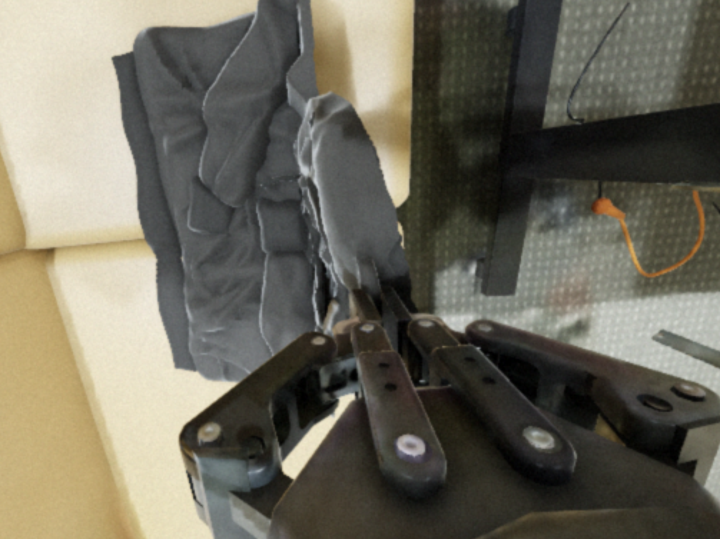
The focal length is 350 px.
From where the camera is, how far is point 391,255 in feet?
0.576

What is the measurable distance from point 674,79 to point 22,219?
1360mm

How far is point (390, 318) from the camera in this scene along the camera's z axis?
0.148 meters

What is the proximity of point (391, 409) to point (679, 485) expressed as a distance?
5.3 centimetres

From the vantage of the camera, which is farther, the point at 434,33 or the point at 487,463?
the point at 434,33

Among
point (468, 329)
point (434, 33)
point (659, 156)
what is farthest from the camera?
point (434, 33)

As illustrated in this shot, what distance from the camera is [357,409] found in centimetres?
9.1

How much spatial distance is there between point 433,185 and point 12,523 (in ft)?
3.136

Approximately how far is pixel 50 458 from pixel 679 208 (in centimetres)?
146.3

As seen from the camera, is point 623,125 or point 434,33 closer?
point 623,125

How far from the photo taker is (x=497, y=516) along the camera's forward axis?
0.217ft

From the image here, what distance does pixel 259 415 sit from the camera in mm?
85

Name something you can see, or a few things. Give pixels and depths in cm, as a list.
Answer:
- black garment (272,166): 36.7 cm

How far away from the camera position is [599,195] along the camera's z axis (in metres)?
1.014

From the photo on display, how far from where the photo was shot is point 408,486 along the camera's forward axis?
6.6 cm

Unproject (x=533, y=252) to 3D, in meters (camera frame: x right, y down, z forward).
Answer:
(0.444, -0.048, 1.030)

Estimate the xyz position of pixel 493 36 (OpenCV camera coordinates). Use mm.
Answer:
(283, -531, 845)

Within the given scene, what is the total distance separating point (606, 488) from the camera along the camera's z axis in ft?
0.241
